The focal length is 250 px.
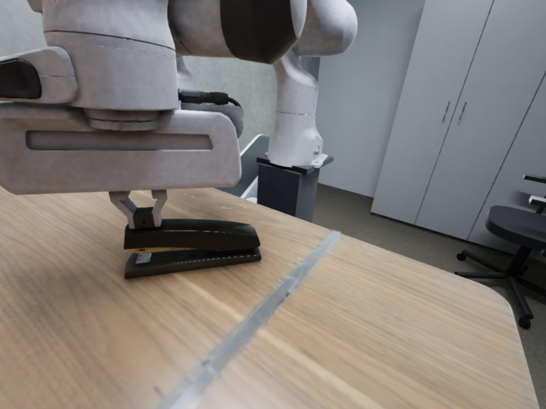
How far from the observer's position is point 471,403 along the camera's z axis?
0.181 metres

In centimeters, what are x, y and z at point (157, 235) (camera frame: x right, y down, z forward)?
(-12.2, 3.4, 26.5)

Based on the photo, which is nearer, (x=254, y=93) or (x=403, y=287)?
(x=403, y=287)

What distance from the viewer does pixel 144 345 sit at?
20.7cm

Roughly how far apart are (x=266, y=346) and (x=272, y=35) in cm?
27.0

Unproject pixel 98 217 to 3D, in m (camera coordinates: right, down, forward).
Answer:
(-0.273, 0.020, 0.390)

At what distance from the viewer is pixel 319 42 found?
0.571m

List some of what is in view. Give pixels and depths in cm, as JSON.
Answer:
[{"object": "black stapler", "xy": [238, 241], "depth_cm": 29.6}]

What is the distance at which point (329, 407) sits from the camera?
0.174 m

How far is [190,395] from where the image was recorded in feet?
0.577

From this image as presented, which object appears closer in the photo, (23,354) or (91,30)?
(91,30)

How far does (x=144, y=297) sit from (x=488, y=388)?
1.022 feet

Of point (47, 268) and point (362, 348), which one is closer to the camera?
point (362, 348)

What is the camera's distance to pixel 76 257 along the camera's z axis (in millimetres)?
302

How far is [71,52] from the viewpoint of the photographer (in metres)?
0.166

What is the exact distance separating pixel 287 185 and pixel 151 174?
49.7 cm

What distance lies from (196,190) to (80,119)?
31.6cm

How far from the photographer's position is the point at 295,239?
0.370 meters
